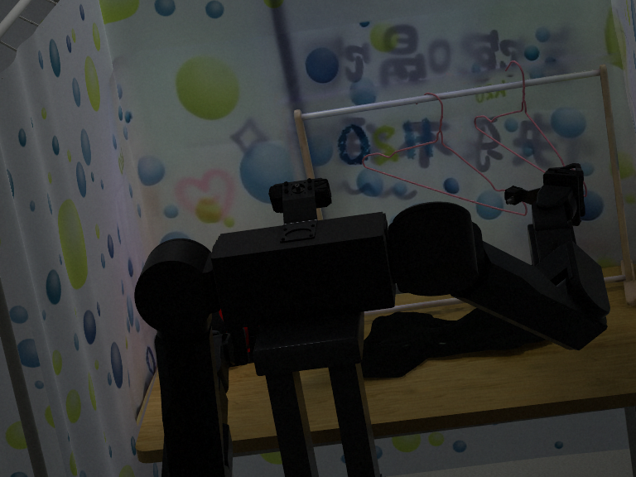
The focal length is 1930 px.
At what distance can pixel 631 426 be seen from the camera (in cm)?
395.4

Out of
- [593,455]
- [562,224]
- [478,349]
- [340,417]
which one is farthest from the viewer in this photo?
[593,455]

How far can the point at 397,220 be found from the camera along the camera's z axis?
9.523 feet

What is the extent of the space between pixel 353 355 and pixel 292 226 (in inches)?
9.73

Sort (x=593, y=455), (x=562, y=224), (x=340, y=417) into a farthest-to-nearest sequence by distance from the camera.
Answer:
(x=593, y=455)
(x=562, y=224)
(x=340, y=417)

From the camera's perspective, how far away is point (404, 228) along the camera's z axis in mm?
2882

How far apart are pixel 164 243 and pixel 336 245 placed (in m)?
0.296

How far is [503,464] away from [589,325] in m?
1.721

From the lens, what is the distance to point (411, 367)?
360.2cm

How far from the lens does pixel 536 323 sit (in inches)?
120.62

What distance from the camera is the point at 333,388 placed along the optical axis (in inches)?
111.60

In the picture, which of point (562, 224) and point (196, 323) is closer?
point (196, 323)

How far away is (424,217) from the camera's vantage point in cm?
286.8

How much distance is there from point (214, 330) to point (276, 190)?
0.474m

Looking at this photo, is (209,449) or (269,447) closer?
(209,449)

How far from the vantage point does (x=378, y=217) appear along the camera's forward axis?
2917 millimetres

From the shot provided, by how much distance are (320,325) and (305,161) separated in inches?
36.10

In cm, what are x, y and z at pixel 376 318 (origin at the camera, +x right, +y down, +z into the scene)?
(11.5, 15.7, 379.3)

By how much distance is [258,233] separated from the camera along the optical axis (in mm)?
2942

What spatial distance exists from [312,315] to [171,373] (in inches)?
9.59

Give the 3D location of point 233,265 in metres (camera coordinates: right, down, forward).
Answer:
(-0.125, 0.040, 2.870)

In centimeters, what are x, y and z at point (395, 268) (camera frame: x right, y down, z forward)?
(11.5, 4.5, 287.0)

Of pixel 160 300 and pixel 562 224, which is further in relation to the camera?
pixel 562 224
